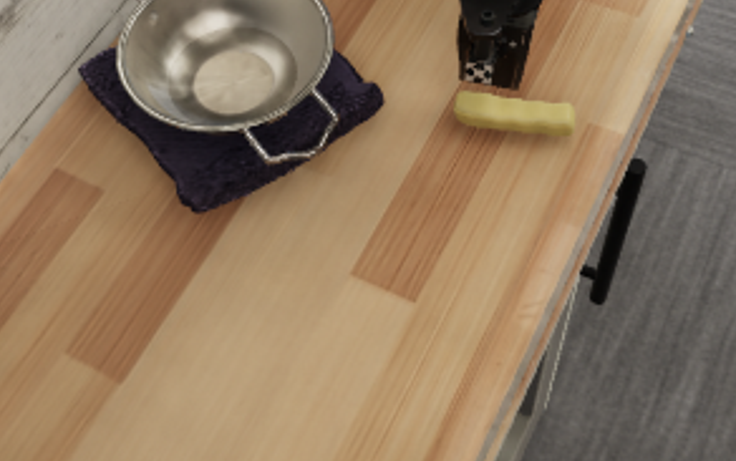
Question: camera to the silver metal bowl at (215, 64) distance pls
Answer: 501 mm.

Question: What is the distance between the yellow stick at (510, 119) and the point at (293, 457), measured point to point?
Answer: 177 mm.

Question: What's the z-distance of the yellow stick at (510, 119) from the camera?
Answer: 480 mm.

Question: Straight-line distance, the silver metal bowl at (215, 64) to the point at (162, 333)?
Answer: 136 mm.

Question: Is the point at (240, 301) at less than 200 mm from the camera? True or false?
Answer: False.

